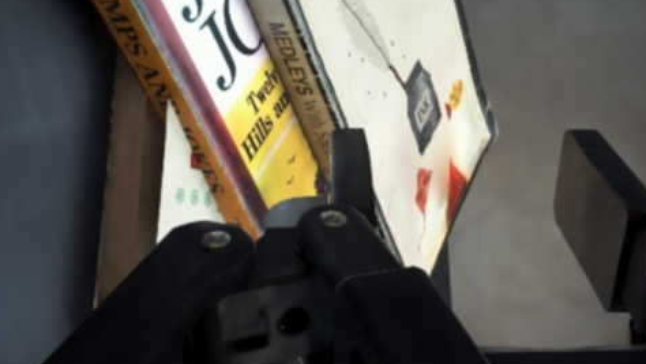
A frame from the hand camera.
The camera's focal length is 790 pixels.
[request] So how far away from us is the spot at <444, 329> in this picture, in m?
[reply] 0.092m
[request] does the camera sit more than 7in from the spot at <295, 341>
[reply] No
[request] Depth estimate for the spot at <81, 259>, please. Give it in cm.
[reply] 20.6cm
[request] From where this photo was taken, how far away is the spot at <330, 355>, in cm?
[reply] 12.9cm
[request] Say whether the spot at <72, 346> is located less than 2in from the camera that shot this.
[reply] No
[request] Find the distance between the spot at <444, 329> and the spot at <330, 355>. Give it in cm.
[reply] 4.1cm
